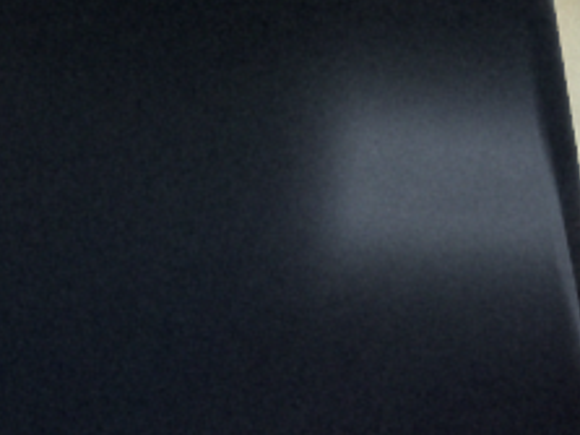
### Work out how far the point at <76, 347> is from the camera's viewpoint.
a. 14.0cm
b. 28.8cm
a

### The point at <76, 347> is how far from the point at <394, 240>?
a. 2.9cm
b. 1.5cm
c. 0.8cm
a

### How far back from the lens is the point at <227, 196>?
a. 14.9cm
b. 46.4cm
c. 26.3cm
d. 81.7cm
a

